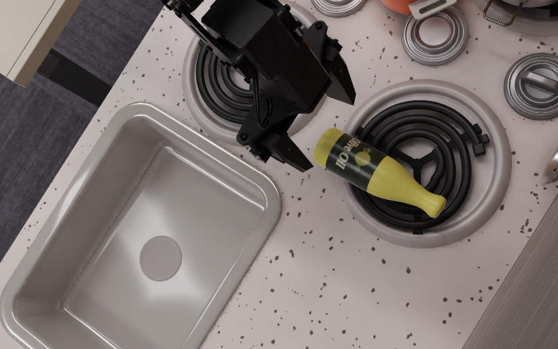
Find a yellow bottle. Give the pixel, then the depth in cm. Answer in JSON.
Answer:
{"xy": [366, 175], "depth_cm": 51.5}

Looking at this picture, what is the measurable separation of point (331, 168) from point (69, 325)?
0.317 meters

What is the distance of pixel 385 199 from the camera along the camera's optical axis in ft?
1.775

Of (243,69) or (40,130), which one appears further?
(40,130)

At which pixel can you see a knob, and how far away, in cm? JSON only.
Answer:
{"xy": [551, 93], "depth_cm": 53.1}

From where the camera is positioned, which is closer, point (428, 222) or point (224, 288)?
point (428, 222)

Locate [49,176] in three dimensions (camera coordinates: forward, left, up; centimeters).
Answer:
(132.9, 45.2, -0.4)

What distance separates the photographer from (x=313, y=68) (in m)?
0.422

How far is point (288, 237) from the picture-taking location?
0.569m

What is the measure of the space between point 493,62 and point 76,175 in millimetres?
381

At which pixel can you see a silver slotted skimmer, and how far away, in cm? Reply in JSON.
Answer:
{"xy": [557, 159], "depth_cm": 50.4}

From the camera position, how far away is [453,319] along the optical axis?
1.722 feet

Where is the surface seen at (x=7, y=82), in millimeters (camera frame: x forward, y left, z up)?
(1396, 562, 189)

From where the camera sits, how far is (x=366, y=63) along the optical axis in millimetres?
581

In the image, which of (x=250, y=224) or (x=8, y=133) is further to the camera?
(x=8, y=133)

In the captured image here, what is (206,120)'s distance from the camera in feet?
1.962

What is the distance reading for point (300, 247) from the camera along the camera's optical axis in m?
0.565

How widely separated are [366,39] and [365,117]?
72 millimetres

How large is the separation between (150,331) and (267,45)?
1.209ft

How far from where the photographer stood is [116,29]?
135.4 centimetres
